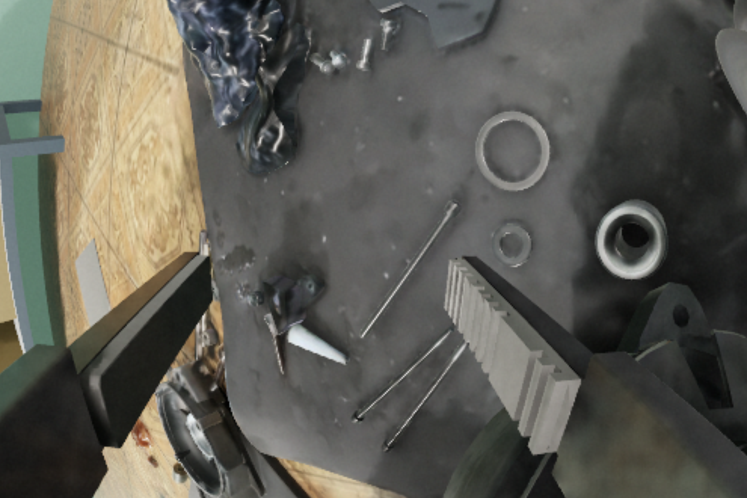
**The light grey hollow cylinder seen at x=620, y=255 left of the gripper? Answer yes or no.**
no

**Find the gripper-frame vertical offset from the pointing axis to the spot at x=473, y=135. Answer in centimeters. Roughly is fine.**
It's 4 centimeters up.

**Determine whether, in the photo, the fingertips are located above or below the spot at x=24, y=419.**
In the photo, the fingertips are above the spot at x=24, y=419.

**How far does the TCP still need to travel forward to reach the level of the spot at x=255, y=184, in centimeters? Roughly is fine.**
22 centimeters forward.

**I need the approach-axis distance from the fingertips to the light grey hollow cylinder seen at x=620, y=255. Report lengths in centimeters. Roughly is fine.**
Still 3 centimeters.

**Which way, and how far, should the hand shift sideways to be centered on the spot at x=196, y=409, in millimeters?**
Best guess: 132 millimeters to the left.

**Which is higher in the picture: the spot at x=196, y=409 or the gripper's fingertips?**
In the picture, the gripper's fingertips appear higher than the spot at x=196, y=409.

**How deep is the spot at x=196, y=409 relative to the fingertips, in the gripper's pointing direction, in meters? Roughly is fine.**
0.23 meters along the approach axis.

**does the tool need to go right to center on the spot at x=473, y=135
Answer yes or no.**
yes

